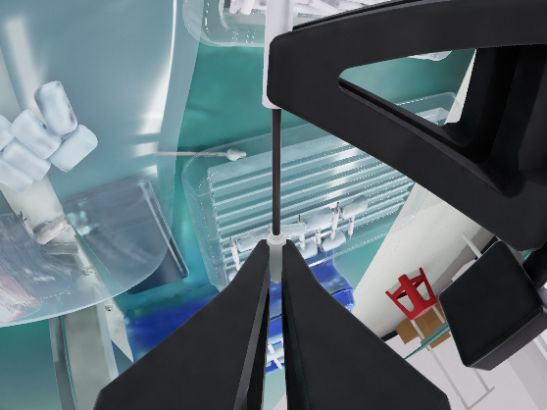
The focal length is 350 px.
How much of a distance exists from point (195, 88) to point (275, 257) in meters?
0.156

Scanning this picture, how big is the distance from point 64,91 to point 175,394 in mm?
195

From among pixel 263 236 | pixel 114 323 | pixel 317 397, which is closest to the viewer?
pixel 317 397

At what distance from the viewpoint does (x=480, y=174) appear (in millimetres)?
74

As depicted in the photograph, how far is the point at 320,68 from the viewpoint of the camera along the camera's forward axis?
6.7 centimetres

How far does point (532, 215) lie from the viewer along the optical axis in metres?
0.068

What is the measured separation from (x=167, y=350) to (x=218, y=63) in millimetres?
198

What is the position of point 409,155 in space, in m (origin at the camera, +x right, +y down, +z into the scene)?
(0.030, -0.011, 0.073)

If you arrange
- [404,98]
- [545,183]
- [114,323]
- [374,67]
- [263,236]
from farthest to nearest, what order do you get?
1. [114,323]
2. [263,236]
3. [404,98]
4. [374,67]
5. [545,183]

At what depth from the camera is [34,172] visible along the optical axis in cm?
19.5

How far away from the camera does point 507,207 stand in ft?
0.229

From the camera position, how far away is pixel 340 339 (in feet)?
0.182

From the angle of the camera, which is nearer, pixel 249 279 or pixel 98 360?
pixel 249 279

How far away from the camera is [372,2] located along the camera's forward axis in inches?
7.96

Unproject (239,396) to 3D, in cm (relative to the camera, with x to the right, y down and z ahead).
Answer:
(-0.5, 2.8, 4.6)

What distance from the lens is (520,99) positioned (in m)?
0.066

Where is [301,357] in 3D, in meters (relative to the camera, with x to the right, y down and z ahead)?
(0.004, 0.024, 0.051)

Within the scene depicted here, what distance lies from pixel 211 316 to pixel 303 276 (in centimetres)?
2.6

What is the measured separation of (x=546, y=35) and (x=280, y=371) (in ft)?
3.787

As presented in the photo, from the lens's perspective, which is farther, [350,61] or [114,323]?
[114,323]

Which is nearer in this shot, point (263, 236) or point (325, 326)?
point (325, 326)

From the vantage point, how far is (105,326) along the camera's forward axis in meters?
0.332
